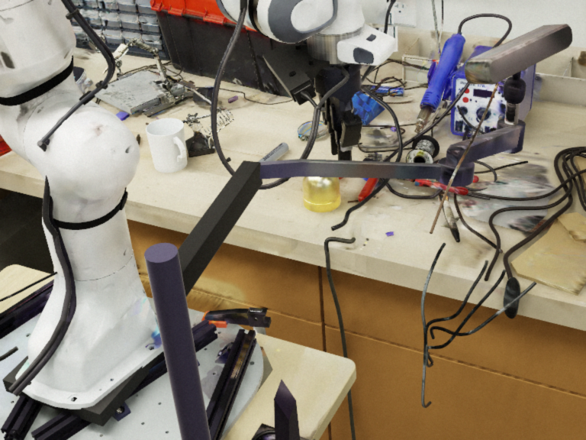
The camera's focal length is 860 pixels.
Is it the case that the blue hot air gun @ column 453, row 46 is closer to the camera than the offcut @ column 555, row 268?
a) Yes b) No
b
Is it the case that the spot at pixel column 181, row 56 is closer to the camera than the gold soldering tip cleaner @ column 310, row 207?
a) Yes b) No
b
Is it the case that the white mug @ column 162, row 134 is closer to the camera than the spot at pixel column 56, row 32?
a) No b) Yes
a
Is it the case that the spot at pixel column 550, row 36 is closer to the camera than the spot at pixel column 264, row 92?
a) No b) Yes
b
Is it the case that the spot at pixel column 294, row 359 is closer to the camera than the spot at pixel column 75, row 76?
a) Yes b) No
a
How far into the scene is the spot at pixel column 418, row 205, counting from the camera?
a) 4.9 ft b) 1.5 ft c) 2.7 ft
a
